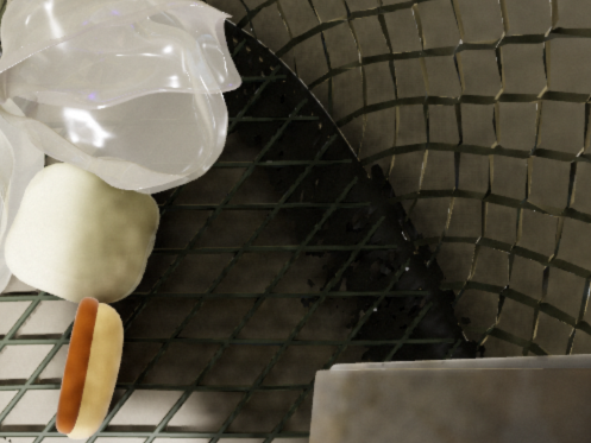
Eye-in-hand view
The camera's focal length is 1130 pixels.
The z-distance from the camera to the empty wrapper at 153,82 is 21cm.
Taking depth into account, the black wire basket at 319,162 and the empty wrapper at 153,82 are 4cm apart.
From where the picture was taken, the black wire basket at 319,162 is about 22cm away.
The estimated depth of pixel 162,280 from the camera is 22cm.
